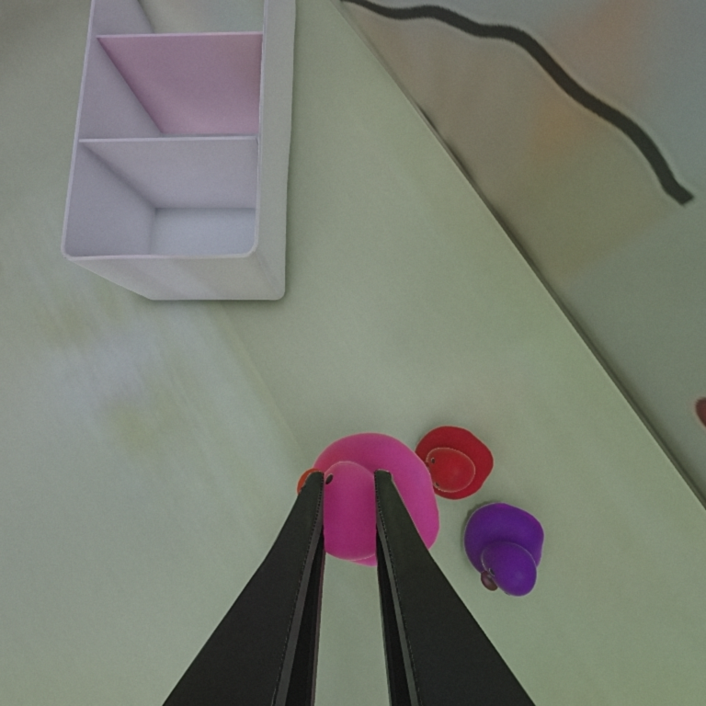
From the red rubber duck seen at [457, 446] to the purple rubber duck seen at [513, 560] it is three inches.
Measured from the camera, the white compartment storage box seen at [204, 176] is eight inches away.
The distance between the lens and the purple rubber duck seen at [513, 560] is seven inches.
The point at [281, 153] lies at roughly nine inches from the camera.
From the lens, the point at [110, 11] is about eight inches away.
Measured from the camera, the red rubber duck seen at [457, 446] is eight inches away.
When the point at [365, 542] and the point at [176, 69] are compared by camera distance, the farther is the point at [176, 69].
